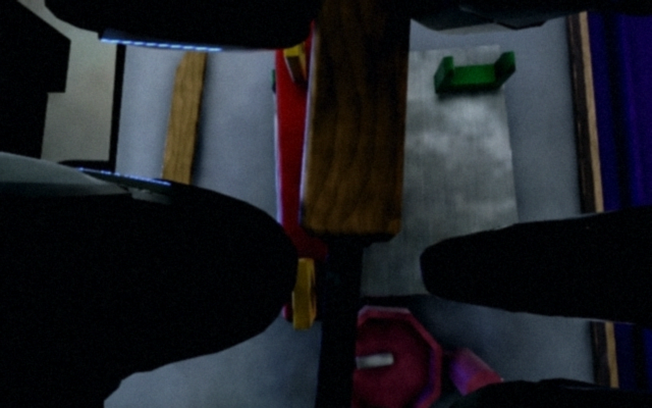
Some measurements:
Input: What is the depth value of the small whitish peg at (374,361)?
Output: 197 mm.
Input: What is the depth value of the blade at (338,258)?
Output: 84 mm.
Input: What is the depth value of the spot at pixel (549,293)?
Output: 63 mm.
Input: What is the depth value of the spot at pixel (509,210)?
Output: 188 mm.
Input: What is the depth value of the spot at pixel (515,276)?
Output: 69 mm.
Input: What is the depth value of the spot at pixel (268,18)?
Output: 80 mm.
